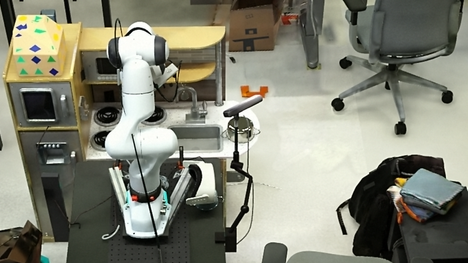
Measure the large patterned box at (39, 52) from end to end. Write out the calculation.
True size ≈ 24.6 cm
Edge pixels: (39, 15), (39, 76)
Size in pixels = 76 - 15 = 61 px
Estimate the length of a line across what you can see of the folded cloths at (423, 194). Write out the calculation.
True size ≈ 27.6 cm
Edge pixels: (394, 206), (454, 182)
Size in pixels = sqrt((454 - 394)^2 + (206 - 182)^2) = 65 px
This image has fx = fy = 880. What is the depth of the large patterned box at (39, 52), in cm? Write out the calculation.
Distance = focal length * true size / size in pixels = 880 * 24.6 / 61 = 354.9 cm
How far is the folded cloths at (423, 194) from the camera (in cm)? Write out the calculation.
Distance = focal length * true size / size in pixels = 880 * 27.6 / 65 = 373.7 cm
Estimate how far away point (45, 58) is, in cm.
349.5
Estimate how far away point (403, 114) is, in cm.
479.6
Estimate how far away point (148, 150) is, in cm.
311.1
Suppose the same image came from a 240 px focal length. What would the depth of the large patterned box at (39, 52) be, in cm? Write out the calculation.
Distance = focal length * true size / size in pixels = 240 * 24.6 / 61 = 96.8 cm
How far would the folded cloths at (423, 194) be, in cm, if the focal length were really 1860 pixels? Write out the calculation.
Distance = focal length * true size / size in pixels = 1860 * 27.6 / 65 = 789.8 cm
